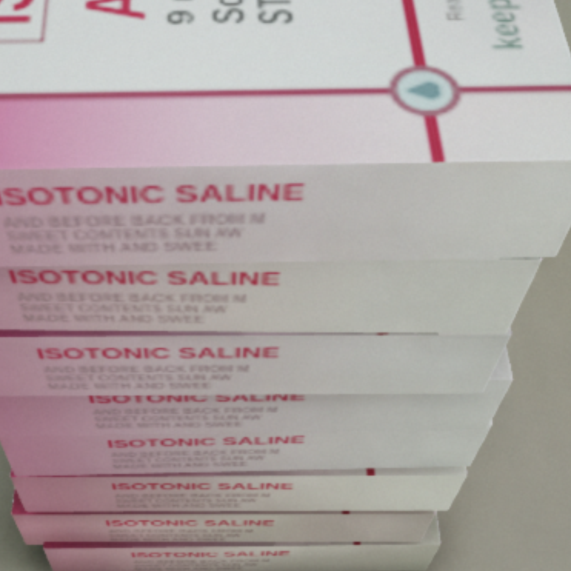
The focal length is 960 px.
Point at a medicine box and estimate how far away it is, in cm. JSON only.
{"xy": [166, 560], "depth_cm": 27.9}
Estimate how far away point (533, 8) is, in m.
0.15
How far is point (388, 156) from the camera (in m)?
0.14
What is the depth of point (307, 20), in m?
0.15
